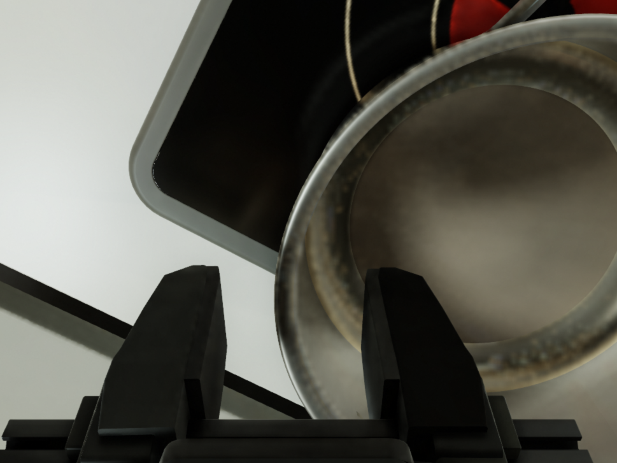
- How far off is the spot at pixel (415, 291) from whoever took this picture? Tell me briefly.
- Its depth is about 12.3 cm.
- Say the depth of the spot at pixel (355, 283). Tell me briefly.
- Looks like 19.0 cm.
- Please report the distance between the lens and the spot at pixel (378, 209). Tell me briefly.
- It's about 18.1 cm away.
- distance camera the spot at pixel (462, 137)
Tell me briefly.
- It's roughly 17.3 cm from the lens.
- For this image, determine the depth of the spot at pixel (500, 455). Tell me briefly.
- The depth is 9.1 cm.
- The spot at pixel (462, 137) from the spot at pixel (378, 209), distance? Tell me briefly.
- About 3.2 cm apart.
